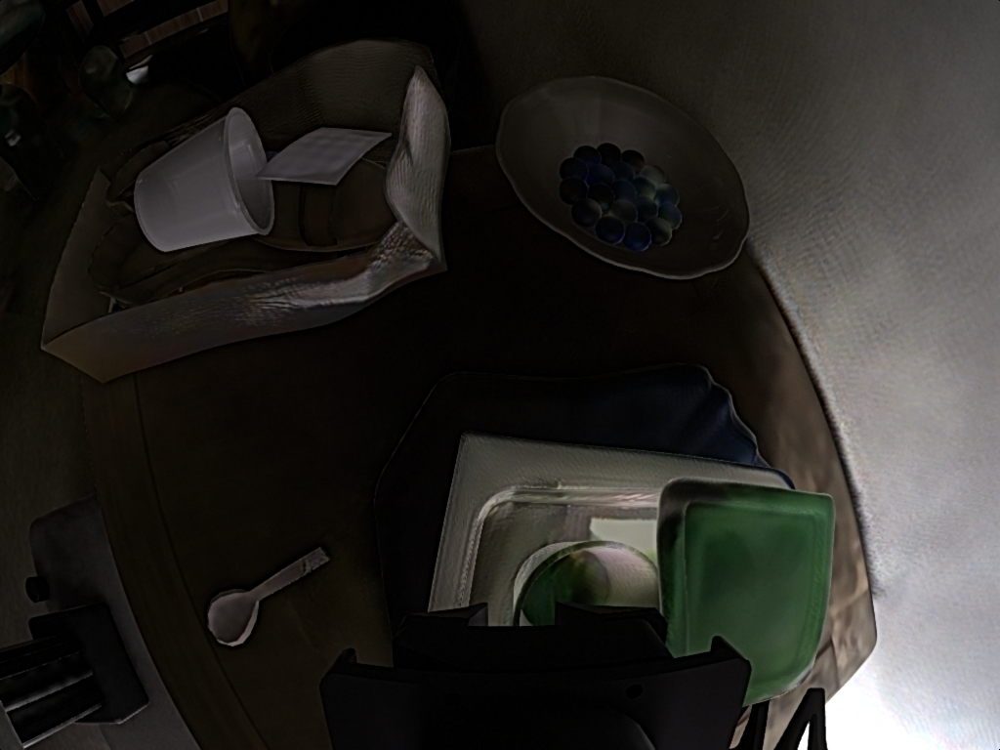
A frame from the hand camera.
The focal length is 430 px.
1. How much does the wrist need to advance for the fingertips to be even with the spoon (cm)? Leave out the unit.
4.0
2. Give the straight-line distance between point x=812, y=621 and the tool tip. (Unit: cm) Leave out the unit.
18.3
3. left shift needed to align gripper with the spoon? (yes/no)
Yes.
